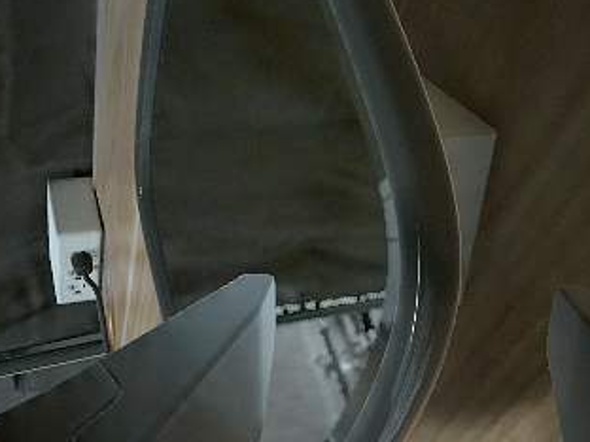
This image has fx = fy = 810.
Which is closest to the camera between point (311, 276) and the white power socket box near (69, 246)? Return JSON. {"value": "point (311, 276)"}
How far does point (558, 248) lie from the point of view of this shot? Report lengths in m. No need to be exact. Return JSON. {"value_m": 0.17}
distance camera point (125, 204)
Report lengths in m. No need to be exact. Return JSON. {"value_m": 0.70}
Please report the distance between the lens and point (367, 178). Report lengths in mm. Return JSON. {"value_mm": 123}
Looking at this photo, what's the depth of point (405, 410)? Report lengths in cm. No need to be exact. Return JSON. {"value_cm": 12}
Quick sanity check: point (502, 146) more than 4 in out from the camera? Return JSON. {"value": true}
